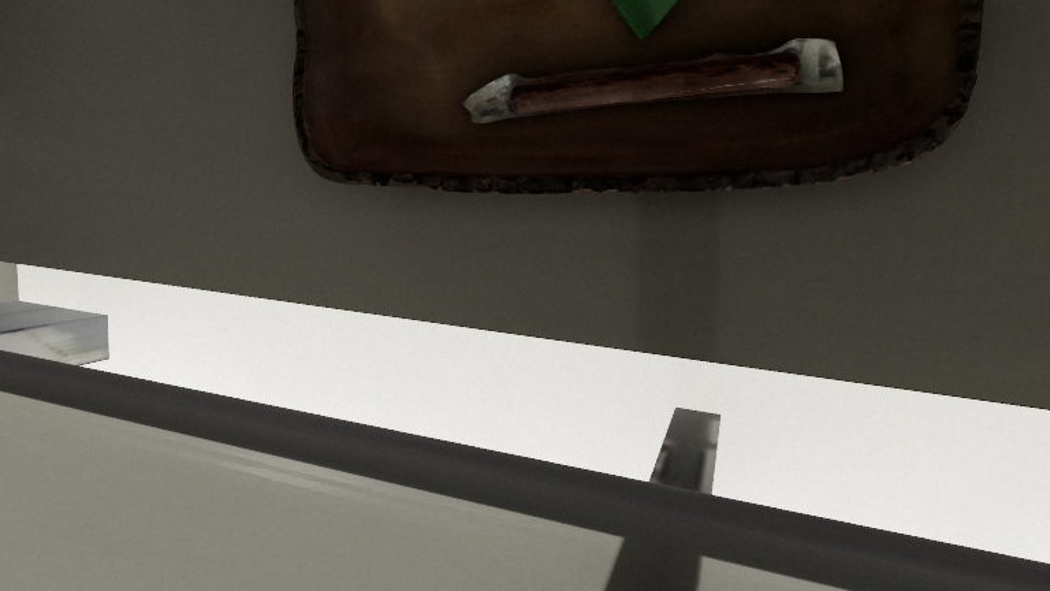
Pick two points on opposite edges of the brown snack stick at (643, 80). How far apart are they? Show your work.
Actual size ≈ 24.9 cm
Opposite edges: (469, 96), (840, 63)
Size in the image = √((840 - 469)² + (96 - 63)²) = 372 px
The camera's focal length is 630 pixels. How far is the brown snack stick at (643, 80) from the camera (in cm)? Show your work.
Distance from the camera = focal length × actual size / size in the image = 630 × 24.9 / 372 = 42.2 cm
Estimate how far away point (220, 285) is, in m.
0.610
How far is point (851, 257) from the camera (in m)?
0.427
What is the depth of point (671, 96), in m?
0.421
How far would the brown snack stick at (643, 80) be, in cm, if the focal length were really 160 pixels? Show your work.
Distance from the camera = focal length × actual size / size in the image = 160 × 24.9 / 372 = 10.7 cm
